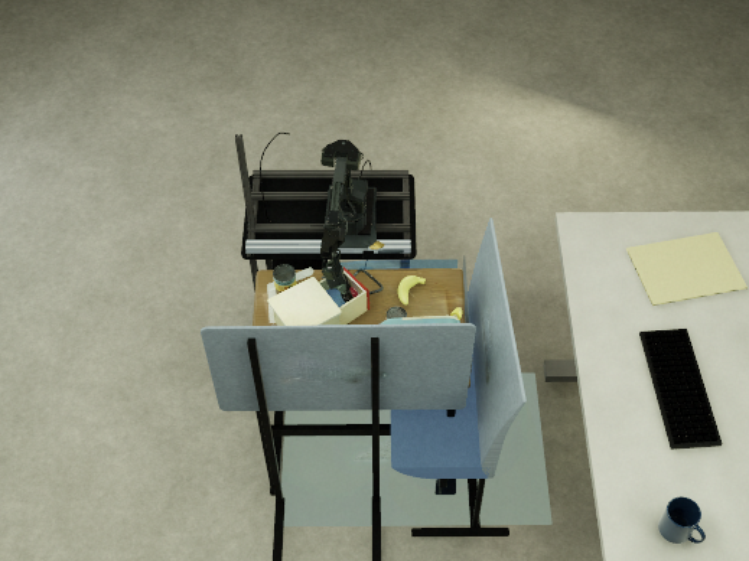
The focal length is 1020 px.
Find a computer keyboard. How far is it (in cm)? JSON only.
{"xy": [670, 368], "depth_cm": 267.8}
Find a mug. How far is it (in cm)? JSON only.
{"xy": [684, 521], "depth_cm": 244.3}
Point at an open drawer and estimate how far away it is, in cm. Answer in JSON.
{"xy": [348, 312], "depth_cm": 282.2}
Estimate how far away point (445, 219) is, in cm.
396.3
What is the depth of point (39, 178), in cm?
409.8
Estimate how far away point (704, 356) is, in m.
2.723
